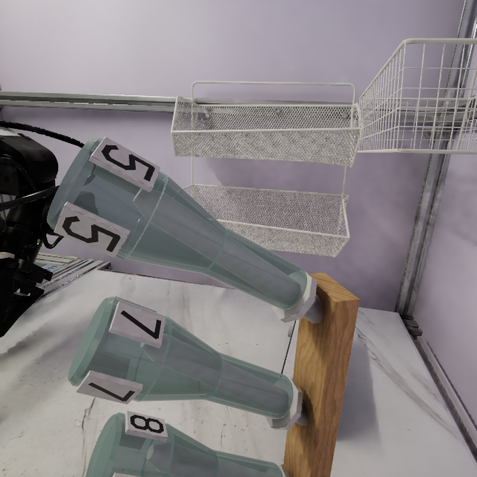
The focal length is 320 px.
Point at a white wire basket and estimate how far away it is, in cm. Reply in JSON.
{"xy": [437, 40], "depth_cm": 23.1}
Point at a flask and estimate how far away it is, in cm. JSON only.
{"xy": [127, 364], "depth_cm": 15.0}
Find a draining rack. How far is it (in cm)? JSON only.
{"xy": [318, 332], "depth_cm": 19.6}
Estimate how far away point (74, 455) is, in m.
0.326
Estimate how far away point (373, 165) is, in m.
0.628
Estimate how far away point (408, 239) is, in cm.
65.1
